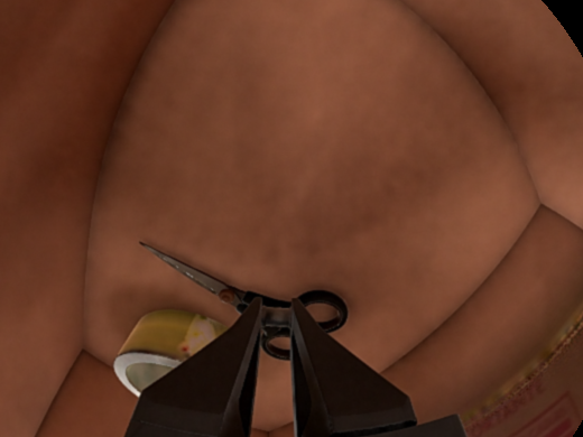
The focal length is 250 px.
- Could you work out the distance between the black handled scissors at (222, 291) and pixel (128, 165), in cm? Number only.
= 8.7
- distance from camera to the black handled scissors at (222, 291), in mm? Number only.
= 133
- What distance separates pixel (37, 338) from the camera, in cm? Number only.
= 8.1
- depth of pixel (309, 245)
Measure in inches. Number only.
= 5.1
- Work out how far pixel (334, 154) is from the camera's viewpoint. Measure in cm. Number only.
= 11.1
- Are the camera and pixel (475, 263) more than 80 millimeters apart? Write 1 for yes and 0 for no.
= 1
